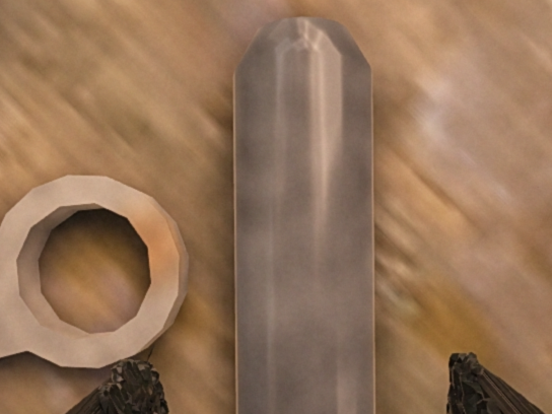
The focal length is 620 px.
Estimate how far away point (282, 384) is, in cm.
9.6
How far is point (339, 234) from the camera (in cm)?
9.6
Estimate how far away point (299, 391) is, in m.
0.095
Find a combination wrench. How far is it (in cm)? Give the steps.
Position in the image: (0, 277)
Edges: (66, 175), (72, 367)
Span in pixels = sqrt((72 - 66)^2 + (367 - 175)^2) = 192 px
Actual span ≈ 3.4 cm
Depth = focal length * actual span / span in pixels = 620 * 3.4 / 192 = 11.0 cm
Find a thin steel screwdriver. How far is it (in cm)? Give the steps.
Position in the image: (282, 320)
Edges: (235, 302), (374, 301)
Span in pixels = sqrt((374 - 235)^2 + (302 - 301)^2) = 139 px
Actual span ≈ 2.3 cm
Depth = focal length * actual span / span in pixels = 620 * 2.3 / 139 = 10.3 cm
